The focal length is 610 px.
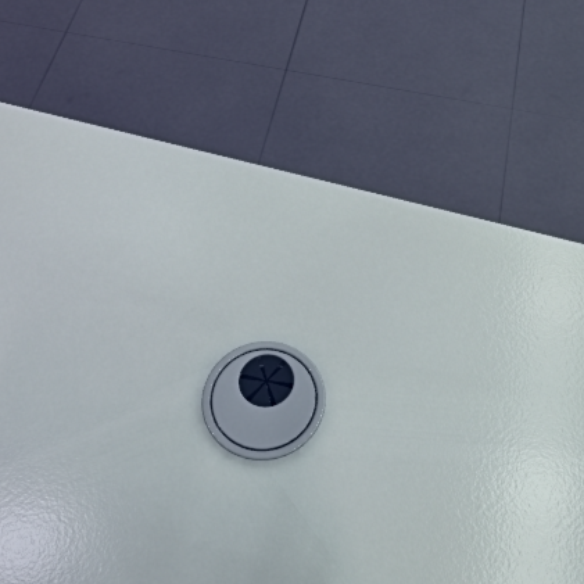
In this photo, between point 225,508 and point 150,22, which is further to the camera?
point 150,22

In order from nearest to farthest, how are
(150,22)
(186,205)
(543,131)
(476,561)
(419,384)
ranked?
(476,561)
(419,384)
(186,205)
(543,131)
(150,22)

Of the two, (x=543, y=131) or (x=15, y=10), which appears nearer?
(x=543, y=131)

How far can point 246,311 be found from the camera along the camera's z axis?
319 mm

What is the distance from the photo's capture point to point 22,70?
1425 millimetres

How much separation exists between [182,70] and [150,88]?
8.2cm

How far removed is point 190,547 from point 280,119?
1.168 meters

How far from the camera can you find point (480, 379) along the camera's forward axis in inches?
11.64

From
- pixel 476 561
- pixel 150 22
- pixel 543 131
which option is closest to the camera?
pixel 476 561

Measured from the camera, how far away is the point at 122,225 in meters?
0.346

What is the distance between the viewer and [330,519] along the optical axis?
270 millimetres

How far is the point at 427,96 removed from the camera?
1349mm

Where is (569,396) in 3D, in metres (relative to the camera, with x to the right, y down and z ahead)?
(0.138, 0.051, 0.289)

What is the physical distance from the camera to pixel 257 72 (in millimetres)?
1397

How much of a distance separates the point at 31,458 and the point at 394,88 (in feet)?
4.070

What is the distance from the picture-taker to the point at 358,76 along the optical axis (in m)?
1.381

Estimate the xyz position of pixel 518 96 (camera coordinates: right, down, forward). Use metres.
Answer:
(0.496, -0.427, 1.339)

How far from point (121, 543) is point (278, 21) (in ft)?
4.573

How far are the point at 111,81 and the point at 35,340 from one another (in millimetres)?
1209

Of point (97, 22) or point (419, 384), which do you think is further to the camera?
point (97, 22)

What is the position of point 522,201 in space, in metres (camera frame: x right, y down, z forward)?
(0.467, -0.182, 1.219)

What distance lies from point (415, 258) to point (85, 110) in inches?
47.53

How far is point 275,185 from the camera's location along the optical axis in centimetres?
35.3
